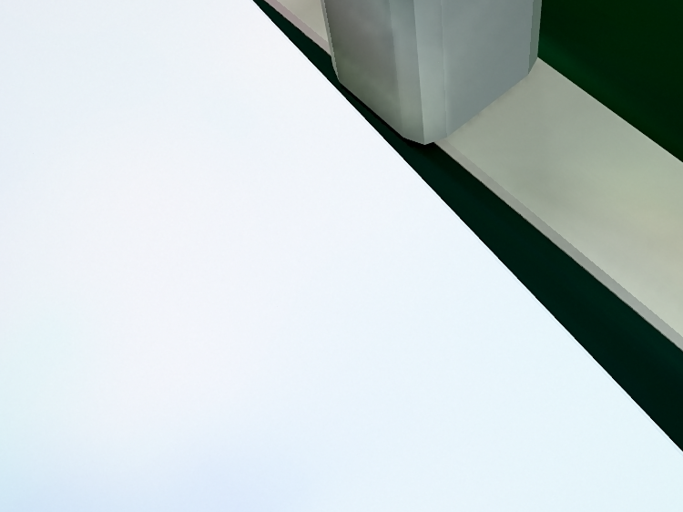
Q1. In this picture, how far from the camera is the spot at pixel x=420, y=31 in cm? Leave out the unit.
A1. 22.1

Q2. For this image, determine the depth of the spot at pixel x=601, y=173. Use cm. Leave out the unit.
A2. 24.5

Q3. Measure how far the spot at pixel x=323, y=70 and the spot at pixel x=427, y=104 are from each other. Use cm. Leave out the unit.
A3. 4.5

Q4. Distance of the spot at pixel x=323, y=70 from the lens in cm? Leave out the unit.
A4. 27.6

Q5. How far off is the spot at pixel x=591, y=338 from the spot at pixel x=587, y=73 in cm? Leave out the unit.
A5. 8.3

Q6. Depth of the spot at pixel x=425, y=112 from the viewer in cm? Leave out the unit.
A6. 24.5

Q7. I want to know how far the spot at pixel x=420, y=31 is from the spot at pixel x=425, y=112. Use cm. Leave out the unit.
A7. 2.9

